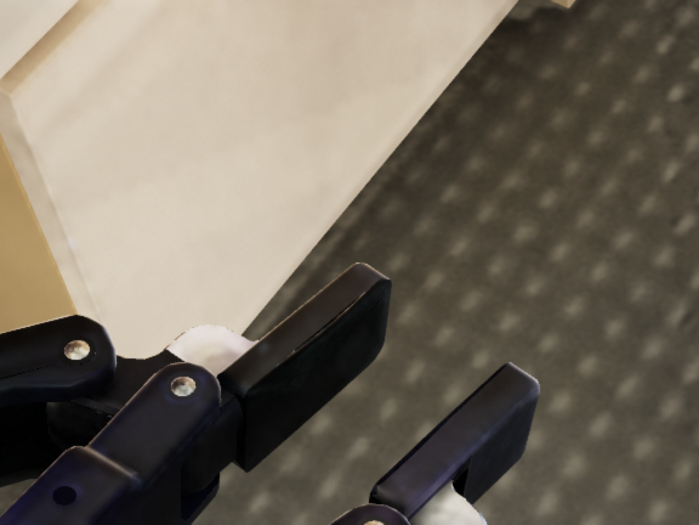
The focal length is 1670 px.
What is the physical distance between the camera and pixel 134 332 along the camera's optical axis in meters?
0.765

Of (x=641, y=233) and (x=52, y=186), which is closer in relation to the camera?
(x=52, y=186)

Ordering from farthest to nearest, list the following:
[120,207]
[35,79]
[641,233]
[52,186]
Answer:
[641,233], [120,207], [52,186], [35,79]

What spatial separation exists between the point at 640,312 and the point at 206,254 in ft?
0.884

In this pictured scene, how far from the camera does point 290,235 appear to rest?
85.8 centimetres

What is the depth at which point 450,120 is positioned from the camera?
101.0cm

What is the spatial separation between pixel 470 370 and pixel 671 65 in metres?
0.243

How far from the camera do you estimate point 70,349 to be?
271mm

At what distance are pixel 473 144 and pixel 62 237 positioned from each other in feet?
1.230

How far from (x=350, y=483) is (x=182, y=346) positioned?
0.616 m

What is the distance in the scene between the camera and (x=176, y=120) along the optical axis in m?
0.707

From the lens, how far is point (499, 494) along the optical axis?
87.7 cm

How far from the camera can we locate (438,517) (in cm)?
26.1

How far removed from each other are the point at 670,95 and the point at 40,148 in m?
0.489

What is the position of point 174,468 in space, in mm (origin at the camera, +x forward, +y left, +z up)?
(262, 27, -32)

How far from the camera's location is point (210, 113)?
0.728 m

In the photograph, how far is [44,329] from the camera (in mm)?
274

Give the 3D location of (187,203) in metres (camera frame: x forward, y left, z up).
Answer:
(0.749, 0.073, 0.026)

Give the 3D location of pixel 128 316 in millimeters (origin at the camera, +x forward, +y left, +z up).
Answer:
(753, 100, -24)

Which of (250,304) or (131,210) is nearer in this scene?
(131,210)

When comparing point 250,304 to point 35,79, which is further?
point 250,304

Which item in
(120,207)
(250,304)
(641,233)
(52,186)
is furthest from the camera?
(641,233)

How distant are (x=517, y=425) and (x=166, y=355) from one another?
0.060 meters
